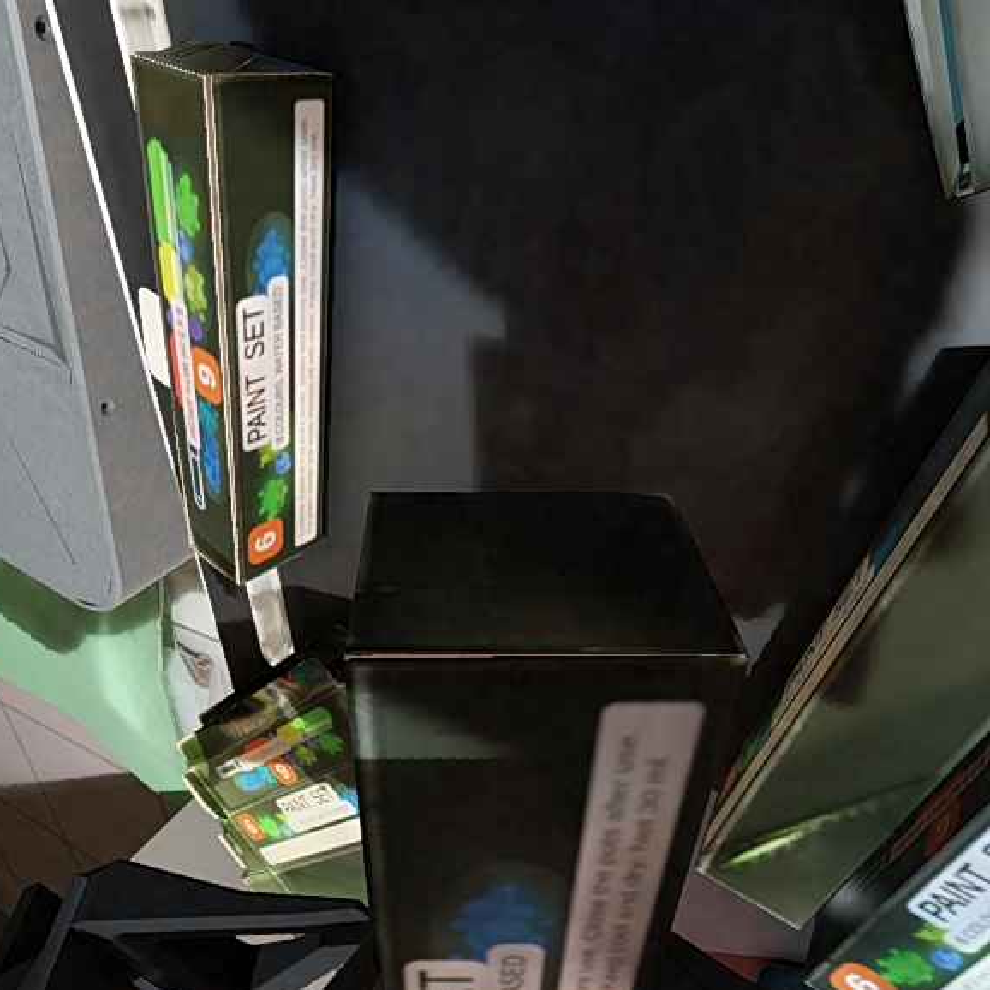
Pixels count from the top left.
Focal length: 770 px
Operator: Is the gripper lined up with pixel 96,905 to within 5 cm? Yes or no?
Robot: No
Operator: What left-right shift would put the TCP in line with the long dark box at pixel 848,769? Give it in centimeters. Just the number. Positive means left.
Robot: -9.5
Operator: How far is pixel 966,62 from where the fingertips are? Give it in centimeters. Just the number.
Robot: 16.8
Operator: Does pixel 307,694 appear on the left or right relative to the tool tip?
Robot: left
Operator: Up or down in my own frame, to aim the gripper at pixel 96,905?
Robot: down
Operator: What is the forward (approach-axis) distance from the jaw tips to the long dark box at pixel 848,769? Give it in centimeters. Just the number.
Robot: 6.8
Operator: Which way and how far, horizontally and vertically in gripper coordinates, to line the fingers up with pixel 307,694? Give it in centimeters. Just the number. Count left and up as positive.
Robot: (7.0, -2.8)
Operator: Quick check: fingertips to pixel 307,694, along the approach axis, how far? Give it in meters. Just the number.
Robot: 0.197
